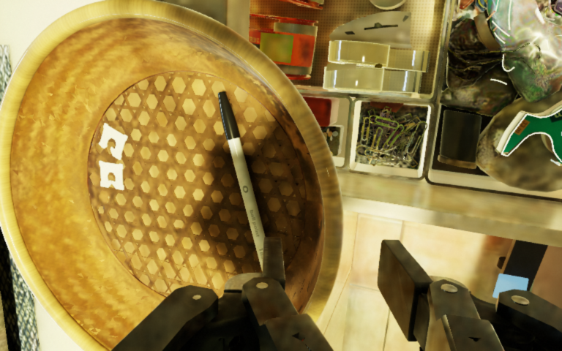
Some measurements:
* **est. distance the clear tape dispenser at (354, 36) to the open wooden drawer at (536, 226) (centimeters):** 21.5
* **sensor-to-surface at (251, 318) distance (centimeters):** 10.7
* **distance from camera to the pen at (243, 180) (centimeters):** 26.7
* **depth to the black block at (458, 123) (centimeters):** 37.5
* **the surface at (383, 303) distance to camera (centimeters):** 127.0
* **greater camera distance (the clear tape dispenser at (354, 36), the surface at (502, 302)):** clear tape dispenser at (354, 36)
